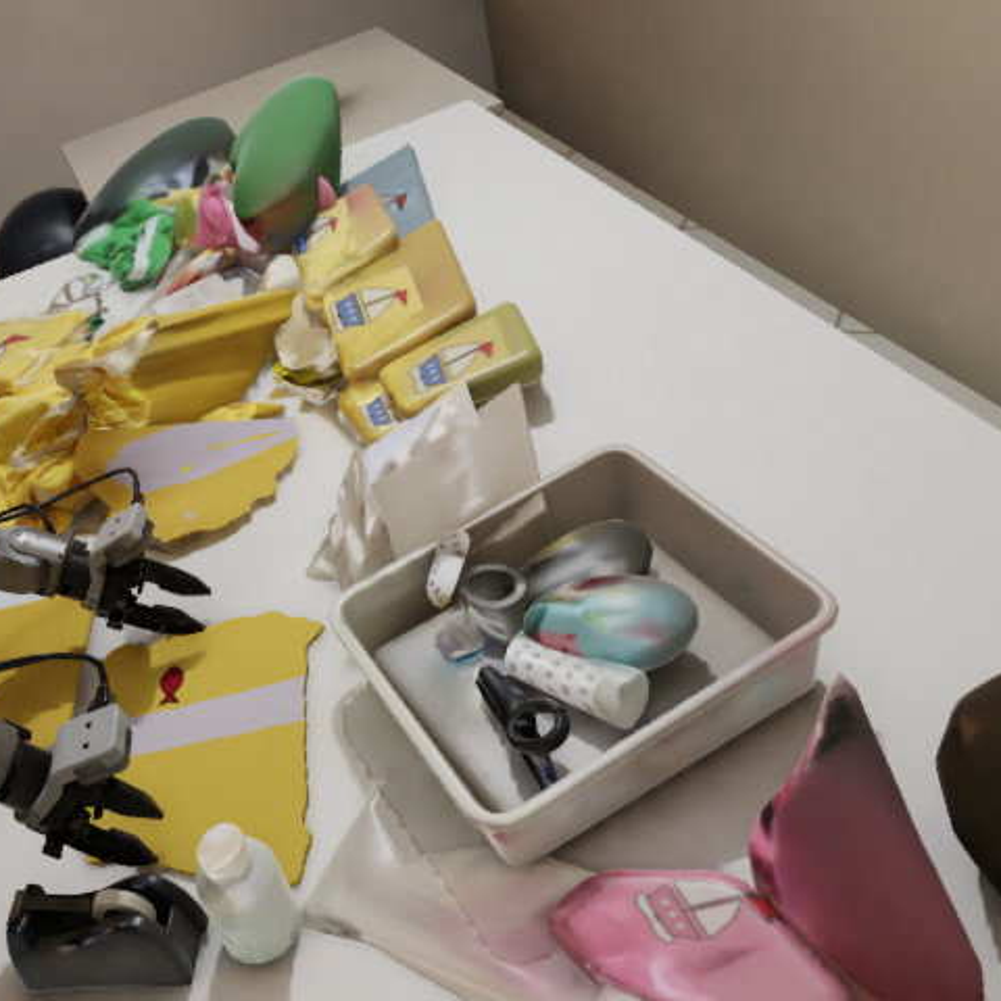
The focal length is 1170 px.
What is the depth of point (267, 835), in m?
0.948
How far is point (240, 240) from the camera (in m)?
1.679
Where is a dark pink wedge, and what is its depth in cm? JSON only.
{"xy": [812, 828], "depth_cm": 73.3}
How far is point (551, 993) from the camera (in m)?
0.792
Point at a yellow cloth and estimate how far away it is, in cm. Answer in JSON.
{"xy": [224, 461], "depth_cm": 132.3}
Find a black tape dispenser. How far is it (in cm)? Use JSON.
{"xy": [124, 947], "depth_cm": 84.7}
